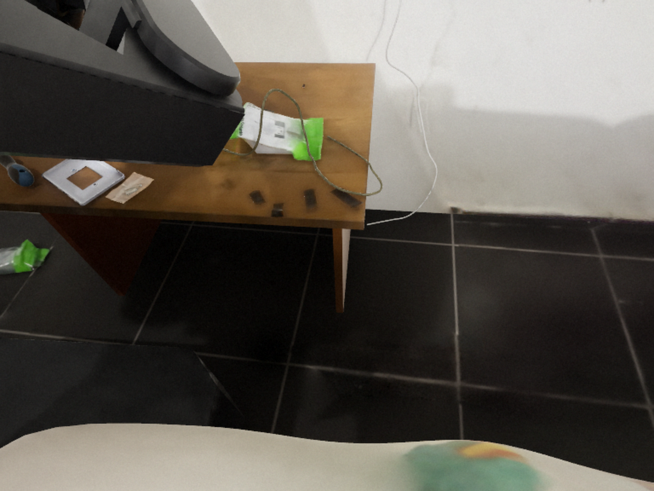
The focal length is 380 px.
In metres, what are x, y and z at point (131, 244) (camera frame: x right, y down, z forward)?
(-0.533, -0.003, 1.032)

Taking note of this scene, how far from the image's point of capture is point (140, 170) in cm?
61.8

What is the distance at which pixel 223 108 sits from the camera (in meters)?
0.31

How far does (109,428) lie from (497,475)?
0.24 meters

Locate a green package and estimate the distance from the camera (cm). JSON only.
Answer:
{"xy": [30, 253], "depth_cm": 108.4}

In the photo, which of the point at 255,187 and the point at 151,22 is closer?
the point at 151,22

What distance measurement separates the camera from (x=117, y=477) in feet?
0.69

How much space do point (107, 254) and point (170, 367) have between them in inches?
17.97

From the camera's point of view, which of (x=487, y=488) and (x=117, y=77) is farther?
(x=117, y=77)

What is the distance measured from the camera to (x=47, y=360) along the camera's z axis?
0.65 metres

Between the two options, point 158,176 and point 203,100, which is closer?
point 203,100

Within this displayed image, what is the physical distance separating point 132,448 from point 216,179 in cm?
43.6

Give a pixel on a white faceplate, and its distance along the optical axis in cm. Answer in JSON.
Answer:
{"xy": [99, 187], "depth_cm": 59.5}

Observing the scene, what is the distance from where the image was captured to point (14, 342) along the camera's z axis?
67.1cm

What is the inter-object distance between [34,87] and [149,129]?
0.08 metres

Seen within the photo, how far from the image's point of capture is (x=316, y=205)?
55.3 centimetres

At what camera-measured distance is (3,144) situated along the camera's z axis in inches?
8.54

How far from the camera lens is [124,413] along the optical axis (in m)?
0.59

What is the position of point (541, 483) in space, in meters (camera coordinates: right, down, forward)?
(0.117, 0.130, 0.207)
